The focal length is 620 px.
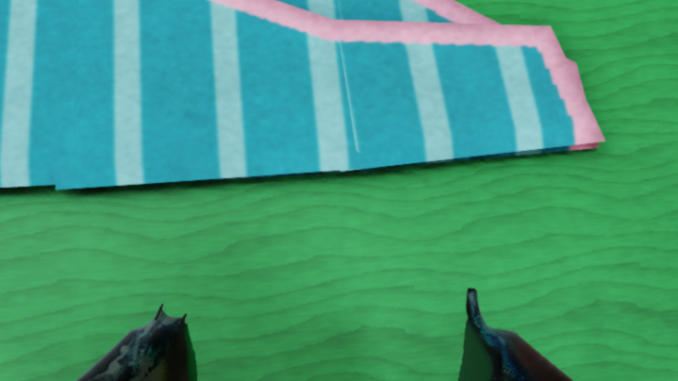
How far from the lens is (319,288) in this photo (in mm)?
160

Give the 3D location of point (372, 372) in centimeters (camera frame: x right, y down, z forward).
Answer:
(0.8, 4.6, 15.5)

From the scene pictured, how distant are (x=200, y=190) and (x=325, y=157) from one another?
0.113 feet

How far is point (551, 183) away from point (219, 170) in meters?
0.093

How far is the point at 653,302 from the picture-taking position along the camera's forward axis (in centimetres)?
16.8

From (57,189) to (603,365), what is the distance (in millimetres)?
147

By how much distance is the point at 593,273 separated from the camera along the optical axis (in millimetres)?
169

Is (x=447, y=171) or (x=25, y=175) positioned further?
(x=447, y=171)

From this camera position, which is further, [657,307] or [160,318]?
[657,307]

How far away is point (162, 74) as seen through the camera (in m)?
0.164

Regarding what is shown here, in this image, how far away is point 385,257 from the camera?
0.164 metres

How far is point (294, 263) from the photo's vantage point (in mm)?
161

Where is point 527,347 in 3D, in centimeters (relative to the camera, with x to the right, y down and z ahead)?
(2.1, 1.8, 6.9)

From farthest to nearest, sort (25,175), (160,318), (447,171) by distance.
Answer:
(447,171), (25,175), (160,318)

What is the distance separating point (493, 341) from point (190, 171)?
0.348ft

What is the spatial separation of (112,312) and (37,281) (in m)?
0.020

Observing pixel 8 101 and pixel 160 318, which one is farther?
pixel 8 101

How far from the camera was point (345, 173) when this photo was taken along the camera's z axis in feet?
0.559

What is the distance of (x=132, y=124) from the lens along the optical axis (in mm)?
159

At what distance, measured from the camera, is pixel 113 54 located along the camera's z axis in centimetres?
16.4

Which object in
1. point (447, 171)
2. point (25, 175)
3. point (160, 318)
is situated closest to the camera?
point (160, 318)

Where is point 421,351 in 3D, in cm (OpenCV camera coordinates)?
(2.1, 4.1, 15.8)
